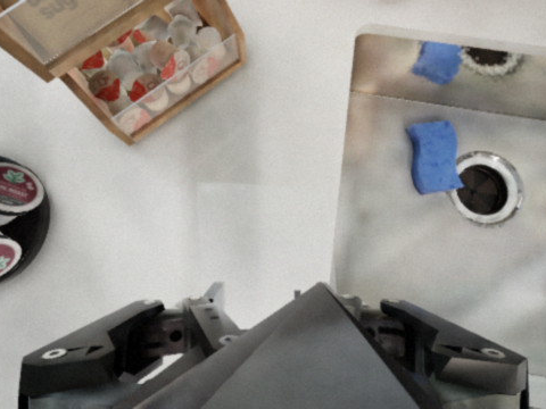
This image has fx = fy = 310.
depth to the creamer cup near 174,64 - 29.9cm
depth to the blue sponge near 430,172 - 49.7cm
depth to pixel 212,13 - 32.6cm
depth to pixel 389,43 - 40.7cm
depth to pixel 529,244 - 50.7cm
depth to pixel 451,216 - 51.2cm
